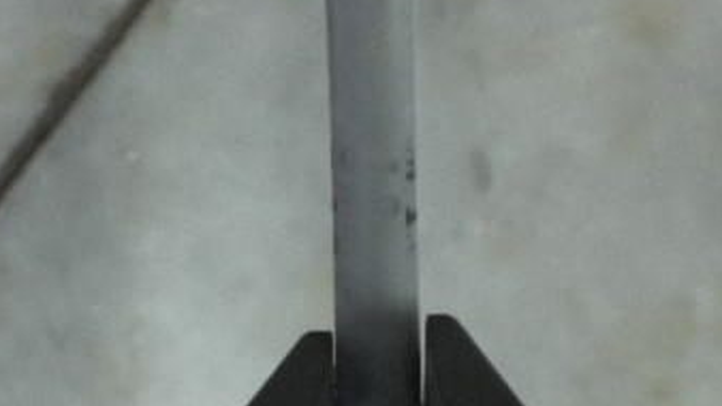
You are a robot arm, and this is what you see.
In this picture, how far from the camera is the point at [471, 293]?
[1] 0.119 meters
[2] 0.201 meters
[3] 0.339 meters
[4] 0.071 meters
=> [2]
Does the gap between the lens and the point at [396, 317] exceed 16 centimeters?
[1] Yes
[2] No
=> [2]
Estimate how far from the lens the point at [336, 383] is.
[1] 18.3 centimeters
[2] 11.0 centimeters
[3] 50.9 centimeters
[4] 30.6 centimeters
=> [2]
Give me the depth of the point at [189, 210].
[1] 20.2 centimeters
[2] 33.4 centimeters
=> [1]
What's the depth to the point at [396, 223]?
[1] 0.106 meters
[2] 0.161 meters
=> [1]
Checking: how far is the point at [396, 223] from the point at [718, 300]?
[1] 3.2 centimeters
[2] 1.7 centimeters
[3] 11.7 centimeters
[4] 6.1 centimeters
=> [3]
